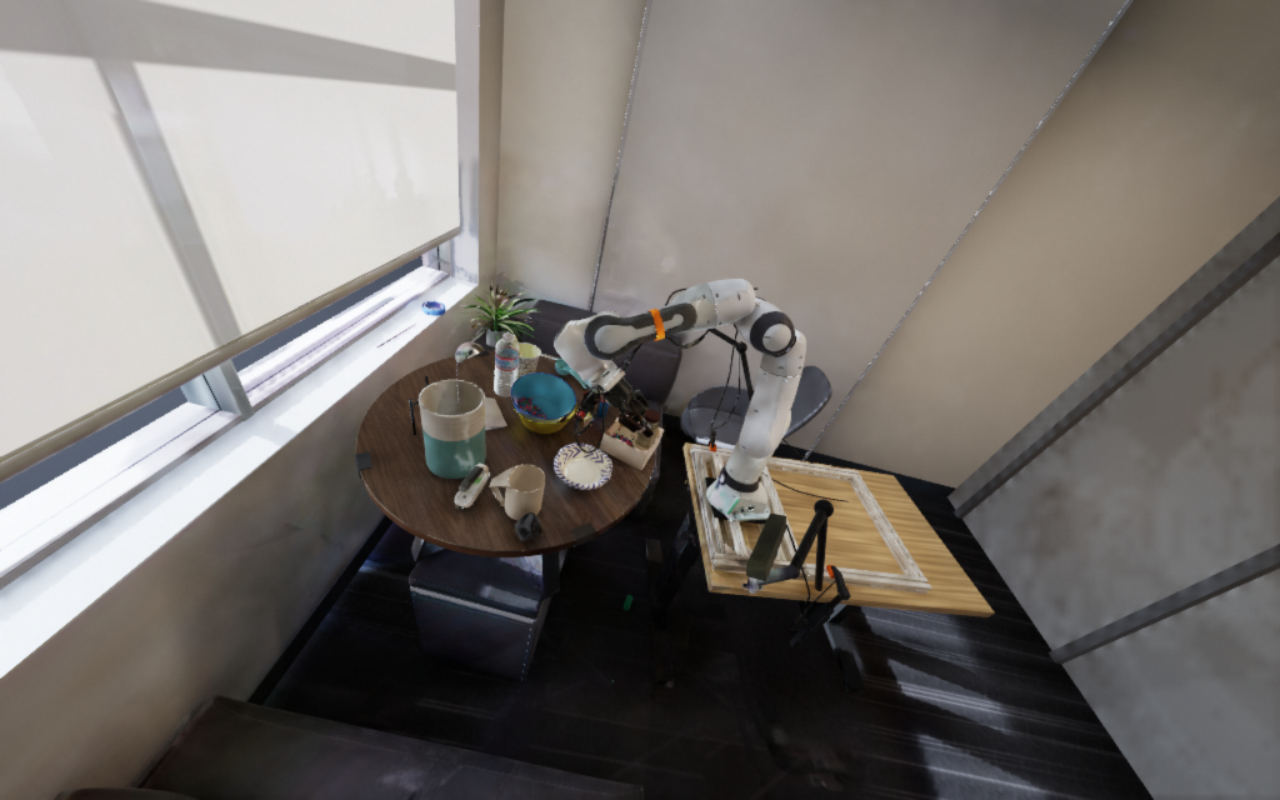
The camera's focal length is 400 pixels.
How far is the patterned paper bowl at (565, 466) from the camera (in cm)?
100.0
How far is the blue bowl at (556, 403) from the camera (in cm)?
107.7
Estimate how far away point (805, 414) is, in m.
2.250
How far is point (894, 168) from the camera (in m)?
1.862
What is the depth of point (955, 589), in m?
1.347
